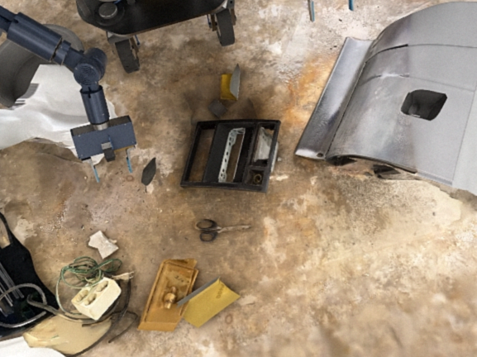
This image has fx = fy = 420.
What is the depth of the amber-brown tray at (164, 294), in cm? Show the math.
Actual span: about 20.7 cm
Edge pixels: (157, 330), (181, 259)
Apparent span = sqrt((181 - 157)^2 + (330 - 259)^2) = 75 px
Depth = focal length * actual span / apparent span = 420 * 20.7 / 75 = 115.9 cm
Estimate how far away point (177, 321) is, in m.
1.159
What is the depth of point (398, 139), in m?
1.107
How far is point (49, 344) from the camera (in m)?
1.193
